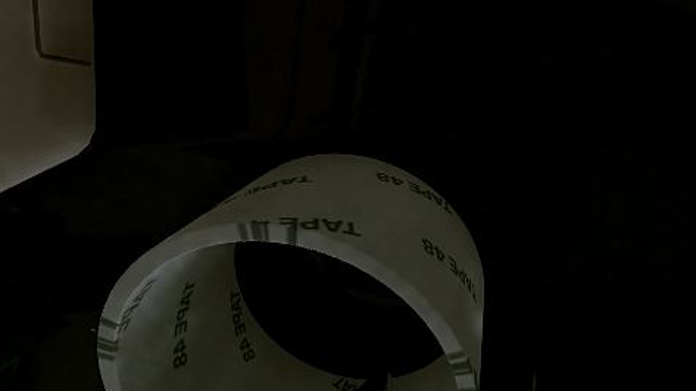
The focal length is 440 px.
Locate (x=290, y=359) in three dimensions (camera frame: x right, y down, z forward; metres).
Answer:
(-0.013, 0.053, 0.149)

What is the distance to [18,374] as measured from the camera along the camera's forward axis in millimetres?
190

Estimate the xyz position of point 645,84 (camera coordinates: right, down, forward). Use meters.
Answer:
(0.072, -0.027, 0.090)

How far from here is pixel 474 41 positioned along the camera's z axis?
0.333ft

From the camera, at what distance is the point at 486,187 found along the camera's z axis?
0.111m

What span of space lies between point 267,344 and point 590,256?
0.333 ft

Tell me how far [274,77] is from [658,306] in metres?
0.121

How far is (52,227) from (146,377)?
6.9 centimetres

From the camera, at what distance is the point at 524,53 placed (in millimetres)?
98

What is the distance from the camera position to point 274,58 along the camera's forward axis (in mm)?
120

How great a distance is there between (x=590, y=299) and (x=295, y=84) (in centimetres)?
9.9

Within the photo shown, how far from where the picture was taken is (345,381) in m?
0.145

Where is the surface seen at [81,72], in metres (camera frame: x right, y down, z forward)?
(-0.058, -0.029, 0.131)

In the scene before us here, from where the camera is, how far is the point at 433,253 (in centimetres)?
9.0

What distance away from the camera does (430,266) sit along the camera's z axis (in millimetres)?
85

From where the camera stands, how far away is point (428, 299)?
0.077 metres
